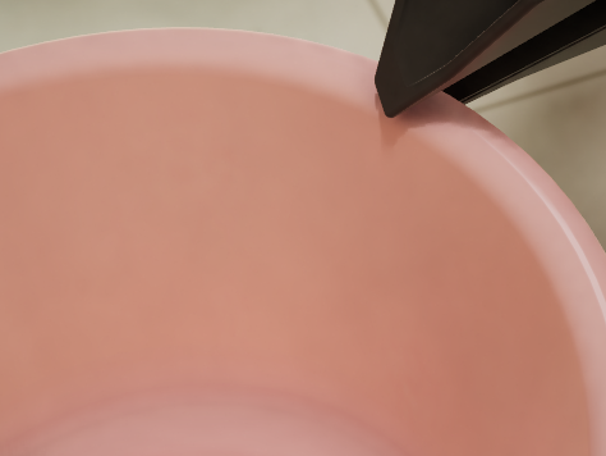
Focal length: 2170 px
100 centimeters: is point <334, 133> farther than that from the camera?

no

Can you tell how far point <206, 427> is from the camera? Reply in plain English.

It's about 68.6 centimeters away.

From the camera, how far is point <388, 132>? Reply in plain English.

Around 60.0 centimeters.

